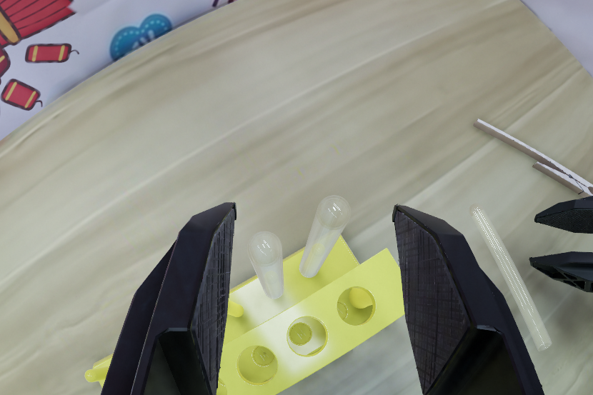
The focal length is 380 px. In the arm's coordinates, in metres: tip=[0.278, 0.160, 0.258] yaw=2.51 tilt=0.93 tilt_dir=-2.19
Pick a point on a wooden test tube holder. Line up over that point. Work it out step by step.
Wooden test tube holder: at (581, 187)
Spot straight below the gripper: (296, 281)
Offset right in the picture ≈ 0.303 m
Offset up in the picture ≈ 0.093 m
Picture right, in the arm's axes = (cos(yaw), sin(yaw)) = (cos(2.51), sin(2.51)) = (-0.807, 0.590)
Picture up, in the arm's axes = (-sin(yaw), cos(yaw)) = (-0.590, -0.807)
Move = offset right · picture right + offset up · picture up = 0.303 · (-0.807, 0.590) + 0.093 · (-0.590, -0.807) = (-0.299, 0.104) m
New position = tip + move = (0.278, 0.160) + (-0.299, 0.104) = (-0.021, 0.264) m
Length of the move = √((-0.299)² + 0.104²) = 0.317 m
Lined up before the move (within 0.02 m)? 0.317 ≥ 0.02, so no
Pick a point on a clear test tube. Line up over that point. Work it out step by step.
Clear test tube: at (479, 213)
Spot straight below the gripper: (296, 281)
Offset right in the picture ≈ 0.160 m
Offset up in the picture ≈ 0.059 m
Picture right, in the arm's axes = (cos(yaw), sin(yaw)) = (cos(2.51), sin(2.51)) = (-0.807, 0.590)
Picture up, in the arm's axes = (-sin(yaw), cos(yaw)) = (-0.590, -0.807)
Move = offset right · picture right + offset up · picture up = 0.160 · (-0.807, 0.590) + 0.059 · (-0.590, -0.807) = (-0.164, 0.047) m
New position = tip + move = (0.278, 0.160) + (-0.164, 0.047) = (0.114, 0.207) m
Length of the move = √((-0.164)² + 0.047²) = 0.171 m
Lined up before the move (within 0.02 m)? 0.171 ≥ 0.02, so no
